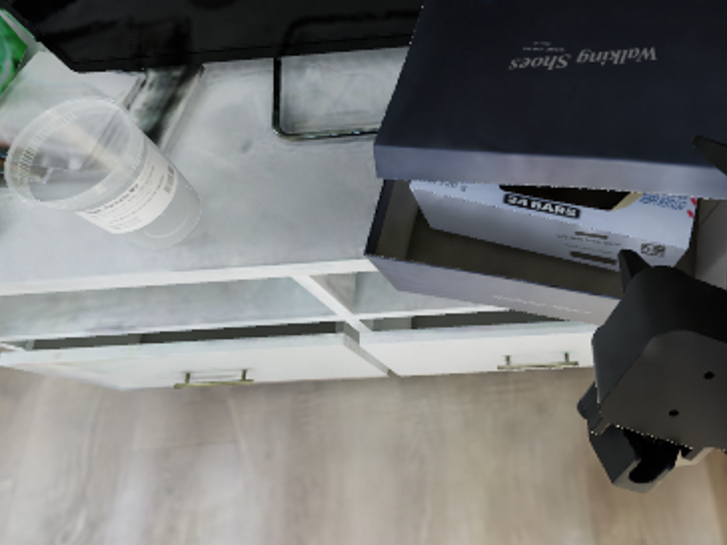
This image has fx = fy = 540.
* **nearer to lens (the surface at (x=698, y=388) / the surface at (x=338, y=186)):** surface at (x=698, y=388)
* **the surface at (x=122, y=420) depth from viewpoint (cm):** 133
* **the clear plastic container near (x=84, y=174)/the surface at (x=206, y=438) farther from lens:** surface at (x=206, y=438)
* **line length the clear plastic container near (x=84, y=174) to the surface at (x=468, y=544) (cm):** 85
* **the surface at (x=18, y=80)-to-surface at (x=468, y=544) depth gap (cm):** 20
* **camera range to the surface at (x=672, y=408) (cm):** 16
